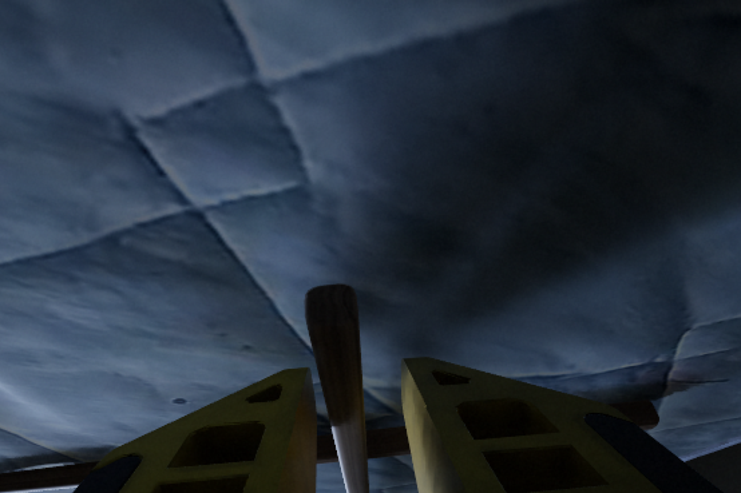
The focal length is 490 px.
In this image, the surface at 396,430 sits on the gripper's right.
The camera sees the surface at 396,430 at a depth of 133mm.
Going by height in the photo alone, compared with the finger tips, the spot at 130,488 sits lower.
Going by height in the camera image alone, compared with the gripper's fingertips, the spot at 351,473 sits lower.
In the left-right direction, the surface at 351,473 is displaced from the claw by 1mm left.
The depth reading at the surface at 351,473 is 120mm.
